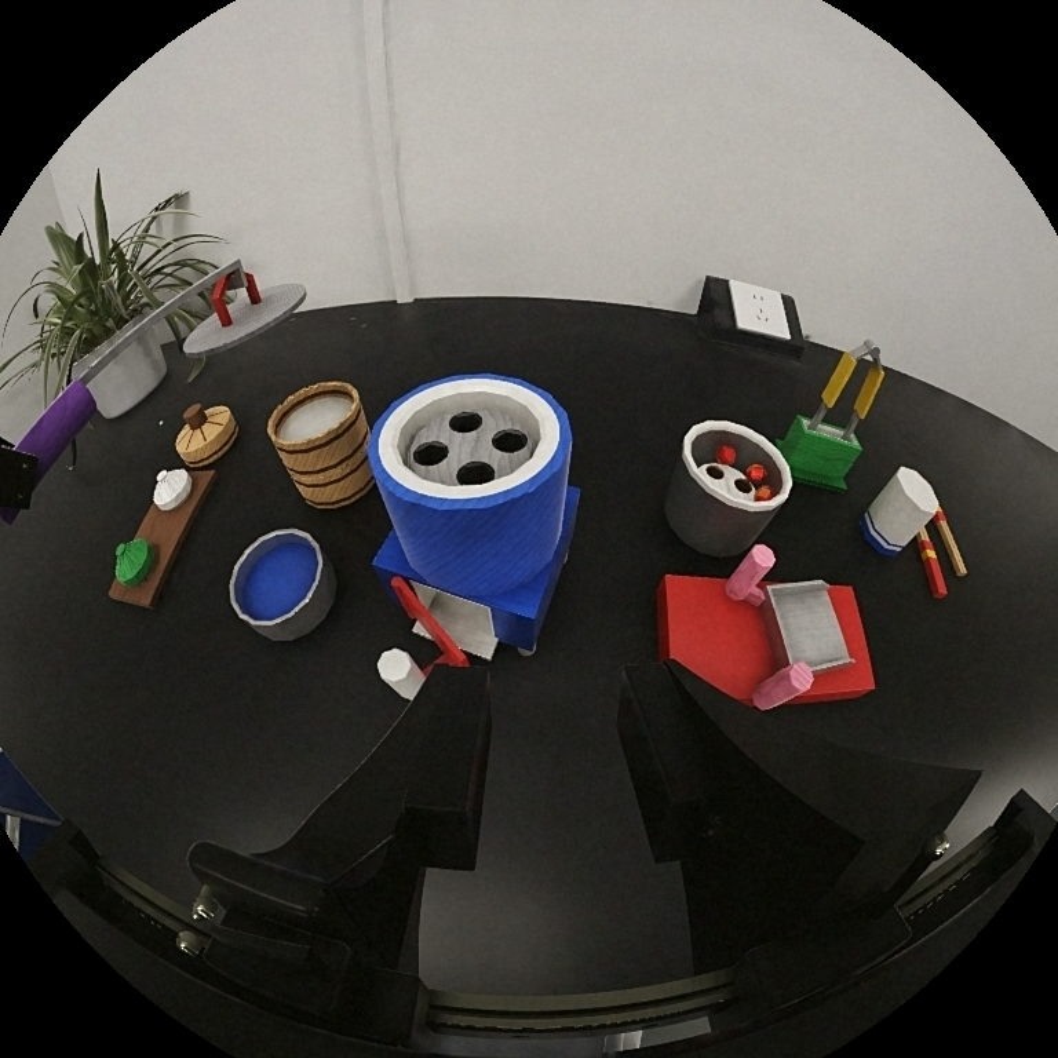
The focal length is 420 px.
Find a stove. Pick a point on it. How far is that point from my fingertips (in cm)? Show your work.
Where the fingertips would meet: at (555, 699), depth ≈ 9.6 cm
Stove: at (473, 546), depth ≈ 16.1 cm
Ahead = object depth - fingertip depth = 16.1 - 9.6 = 6.5 cm
Right of the fingertips ≈ -2.8 cm
Down from the fingertips ≈ -3.5 cm
Distance = sqrt(ahead^2 + right^2 + down^2) = sqrt(6.5^2 + (-2.8)^2 + (-3.5)^2) = 7.9 cm
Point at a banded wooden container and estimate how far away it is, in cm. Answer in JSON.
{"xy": [313, 419], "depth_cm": 27.8}
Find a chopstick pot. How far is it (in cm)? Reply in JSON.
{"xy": [879, 528], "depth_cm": 27.8}
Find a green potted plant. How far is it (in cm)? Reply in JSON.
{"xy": [101, 327], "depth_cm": 31.9}
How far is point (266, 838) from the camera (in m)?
0.16
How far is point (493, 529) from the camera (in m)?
0.15
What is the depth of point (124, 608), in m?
0.24
